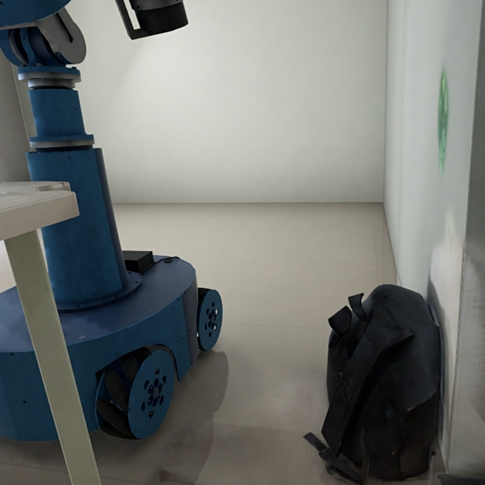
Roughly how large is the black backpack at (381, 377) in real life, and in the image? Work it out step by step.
Physical span ≈ 38.5 cm
Edge pixels: (371, 475), (392, 284)
Span in the image = √((392 − 371)² + (475 − 284)²) = 192 px
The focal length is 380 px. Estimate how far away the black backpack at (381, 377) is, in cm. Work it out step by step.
Depth = focal length × physical span ÷ span in the image = 380 × 38.5 ÷ 192 = 76.2 cm
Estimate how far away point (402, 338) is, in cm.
73.9
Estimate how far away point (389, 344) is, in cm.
74.3
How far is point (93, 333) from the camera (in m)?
0.81
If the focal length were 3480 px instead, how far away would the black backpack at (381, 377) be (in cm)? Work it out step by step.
Depth = focal length × physical span ÷ span in the image = 3480 × 38.5 ÷ 192 = 697.8 cm
